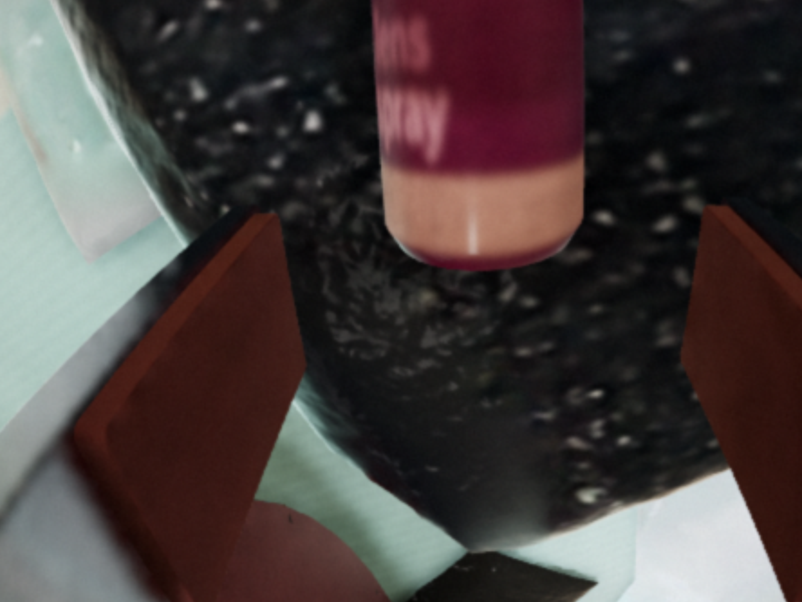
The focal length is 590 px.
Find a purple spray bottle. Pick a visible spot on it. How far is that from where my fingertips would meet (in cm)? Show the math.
Where the fingertips would meet: pixel (492, 290), depth: about 7.5 cm
Purple spray bottle: pixel (465, 165), depth: about 7.3 cm
Forward = object depth - fingertip depth = 7.3 - 7.5 = -0.2 cm
Right of the fingertips: about -0.3 cm
Down from the fingertips: about -1.6 cm
Straight-line distance = sqrt(forward^2 + right^2 + down^2) = sqrt((-0.2)^2 + (-0.3)^2 + (-1.6)^2) = 1.6 cm
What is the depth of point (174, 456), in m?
0.042
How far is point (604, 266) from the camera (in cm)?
11.3
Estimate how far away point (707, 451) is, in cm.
13.7
